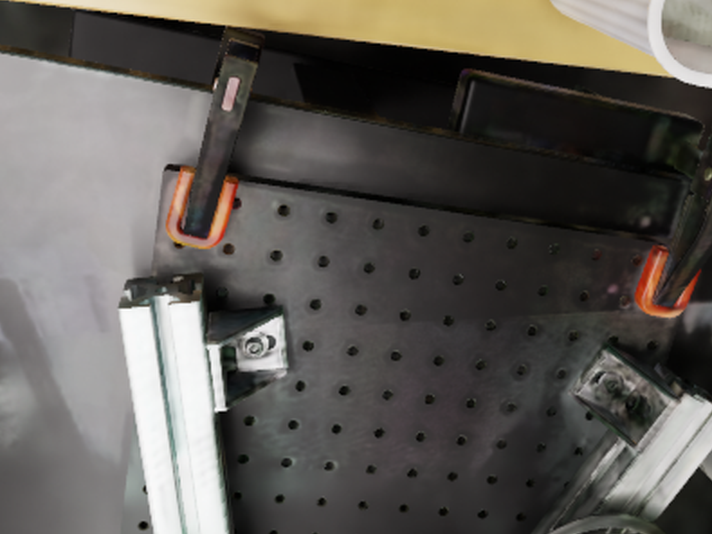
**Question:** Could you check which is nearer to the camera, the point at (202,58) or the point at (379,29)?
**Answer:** the point at (379,29)

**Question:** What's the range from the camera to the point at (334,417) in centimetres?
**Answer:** 53.5 cm

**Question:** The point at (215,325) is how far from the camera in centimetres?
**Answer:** 48.4 cm

